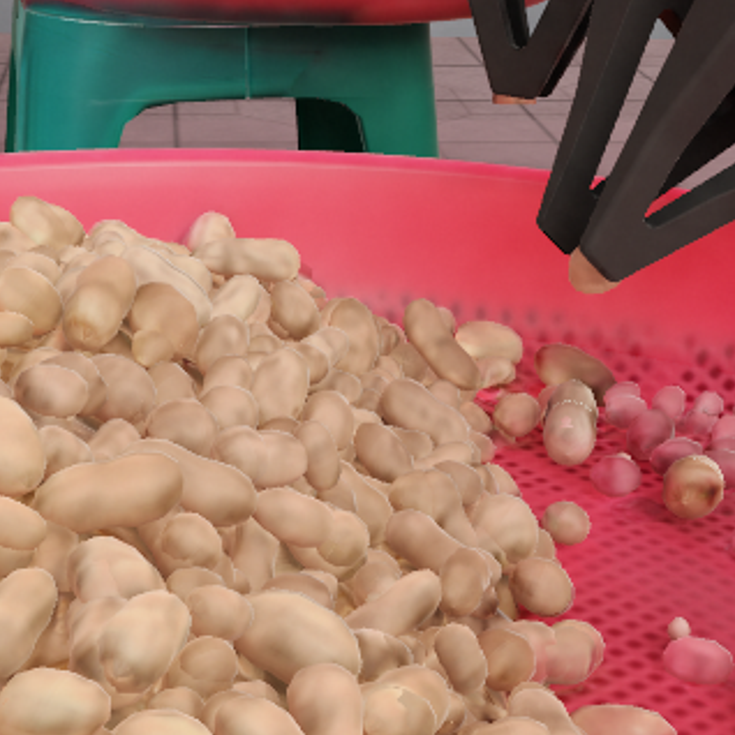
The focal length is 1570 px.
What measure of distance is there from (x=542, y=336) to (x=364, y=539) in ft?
0.707

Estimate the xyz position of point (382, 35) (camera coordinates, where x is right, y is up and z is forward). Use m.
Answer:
(0.011, 0.241, 1.138)

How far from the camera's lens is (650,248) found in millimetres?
364

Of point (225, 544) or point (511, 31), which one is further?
point (511, 31)

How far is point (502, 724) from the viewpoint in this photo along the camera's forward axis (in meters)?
0.272

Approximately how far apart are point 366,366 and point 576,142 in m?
0.090

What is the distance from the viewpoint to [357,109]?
114.9 cm

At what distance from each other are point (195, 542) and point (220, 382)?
8.1cm

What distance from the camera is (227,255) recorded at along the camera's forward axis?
1.447 ft

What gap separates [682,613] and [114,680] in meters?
0.187

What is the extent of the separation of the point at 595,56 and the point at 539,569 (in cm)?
12.1

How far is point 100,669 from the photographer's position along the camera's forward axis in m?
0.225

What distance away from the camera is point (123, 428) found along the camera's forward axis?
298 mm

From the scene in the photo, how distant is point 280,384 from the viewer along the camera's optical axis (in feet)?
1.184

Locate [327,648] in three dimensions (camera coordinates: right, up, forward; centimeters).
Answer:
(-0.7, -4.7, 26.4)

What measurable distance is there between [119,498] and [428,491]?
0.102m

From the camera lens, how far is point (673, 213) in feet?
1.191

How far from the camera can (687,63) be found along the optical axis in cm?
34.2

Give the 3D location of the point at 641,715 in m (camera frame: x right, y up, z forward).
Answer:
(0.054, -0.069, 0.311)
